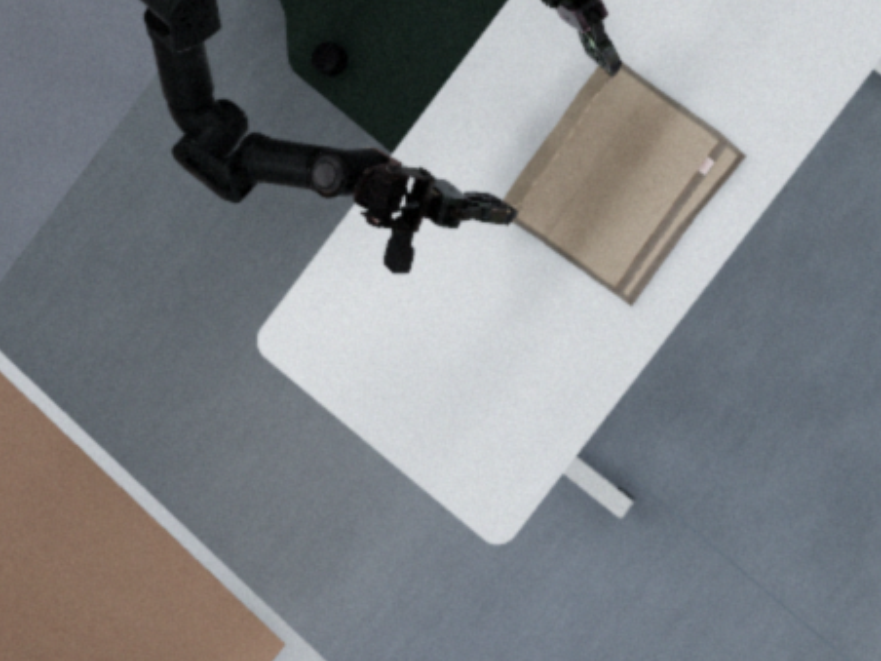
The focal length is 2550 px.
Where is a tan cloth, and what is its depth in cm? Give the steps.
Location: (612, 180)
Endpoints: (564, 257), (678, 102)
Span in the image = √((678 − 564)² + (257 − 102)²) = 192 px
Physical span ≈ 33.2 cm
Depth = focal length × physical span ÷ span in the image = 2550 × 33.2 ÷ 192 = 440.9 cm
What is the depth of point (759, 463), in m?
5.157
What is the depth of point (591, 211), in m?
4.424
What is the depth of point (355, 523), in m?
5.294
